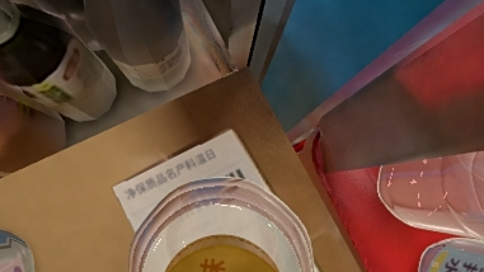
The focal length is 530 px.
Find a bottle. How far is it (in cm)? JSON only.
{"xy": [23, 33], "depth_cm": 29.0}
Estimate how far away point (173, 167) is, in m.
0.31
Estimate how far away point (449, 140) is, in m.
0.16
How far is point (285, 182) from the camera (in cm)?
31.1
